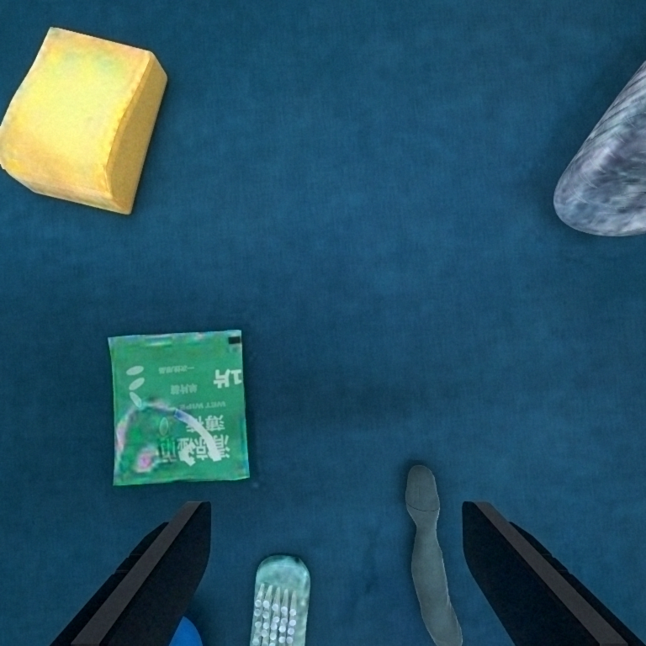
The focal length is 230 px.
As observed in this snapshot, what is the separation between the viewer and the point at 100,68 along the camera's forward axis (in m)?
0.143

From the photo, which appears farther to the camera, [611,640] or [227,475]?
[227,475]

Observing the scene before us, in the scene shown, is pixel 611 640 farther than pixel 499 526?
No

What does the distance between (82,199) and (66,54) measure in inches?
3.45

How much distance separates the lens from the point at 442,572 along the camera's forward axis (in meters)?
0.138

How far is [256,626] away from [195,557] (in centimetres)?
13.2

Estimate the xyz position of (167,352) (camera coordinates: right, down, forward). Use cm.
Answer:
(-10.4, 2.0, 15.3)

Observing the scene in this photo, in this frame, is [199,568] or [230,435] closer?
[199,568]

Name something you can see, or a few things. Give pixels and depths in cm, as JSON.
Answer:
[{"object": "yellow block", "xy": [102, 86], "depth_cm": 14.1}, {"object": "grey stick", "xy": [428, 595], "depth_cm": 13.8}, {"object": "mint green brush", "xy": [275, 605], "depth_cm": 13.7}, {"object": "green packet", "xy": [191, 394], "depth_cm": 15.0}]

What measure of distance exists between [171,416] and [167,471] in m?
0.037

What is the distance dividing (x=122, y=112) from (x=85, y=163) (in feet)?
0.127

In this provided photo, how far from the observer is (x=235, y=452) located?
0.151 meters

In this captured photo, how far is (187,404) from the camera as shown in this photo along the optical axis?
15.0 cm

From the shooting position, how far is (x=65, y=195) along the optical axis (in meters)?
0.152

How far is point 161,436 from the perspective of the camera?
15.0cm

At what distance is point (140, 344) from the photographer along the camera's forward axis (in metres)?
0.153

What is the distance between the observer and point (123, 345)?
15.3cm

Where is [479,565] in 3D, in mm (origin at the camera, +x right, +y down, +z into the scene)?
(47, 74, 69)
